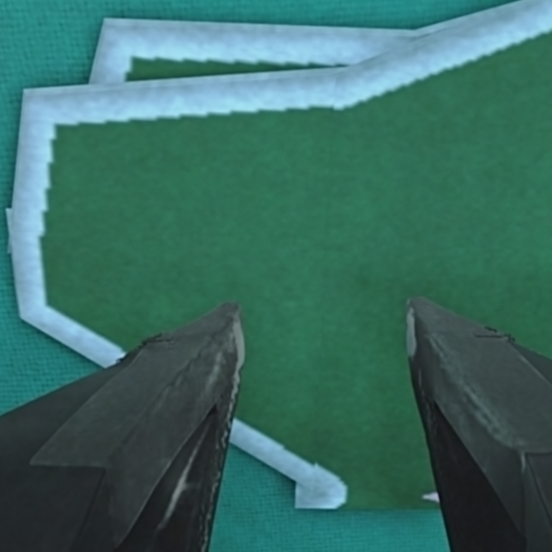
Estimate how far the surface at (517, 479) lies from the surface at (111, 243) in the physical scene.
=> 13.1 cm
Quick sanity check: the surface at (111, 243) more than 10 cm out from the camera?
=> Yes
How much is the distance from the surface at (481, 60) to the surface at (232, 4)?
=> 5.7 cm
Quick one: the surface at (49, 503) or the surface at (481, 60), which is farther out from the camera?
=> The surface at (481, 60)
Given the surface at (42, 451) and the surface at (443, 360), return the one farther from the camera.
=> The surface at (443, 360)
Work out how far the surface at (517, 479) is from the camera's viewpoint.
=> 8.8 cm
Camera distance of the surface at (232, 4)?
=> 18.5 cm
